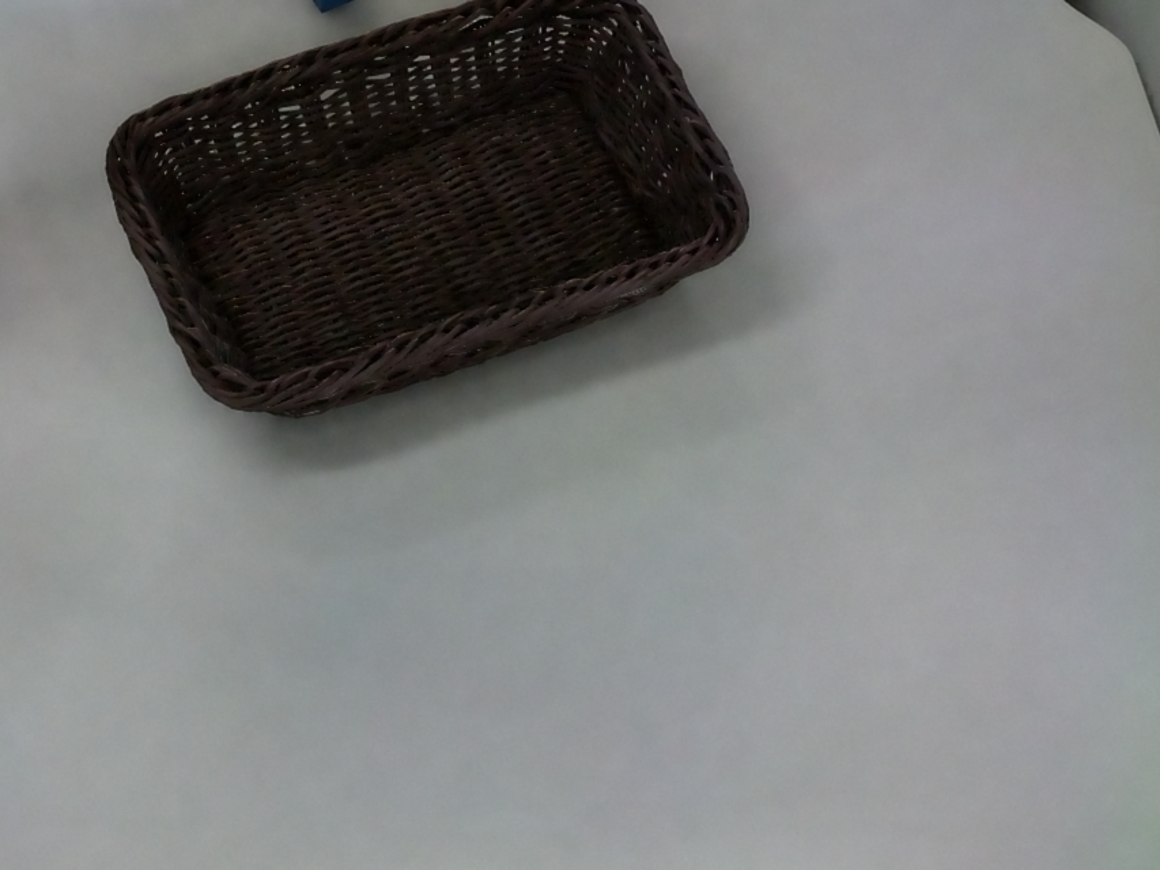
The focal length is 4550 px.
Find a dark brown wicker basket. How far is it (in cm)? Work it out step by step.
Position in the image: (195, 321)
Opposite edges: (152, 287), (697, 105)
Span in pixels = sqrt((697 - 152)^2 + (287 - 105)^2) = 575 px
Real span ≈ 29.7 cm
Distance = focal length * real span / span in pixels = 4550 * 29.7 / 575 = 235.0 cm
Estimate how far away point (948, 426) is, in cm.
230.6
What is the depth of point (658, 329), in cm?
233.4
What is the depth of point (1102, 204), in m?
2.385
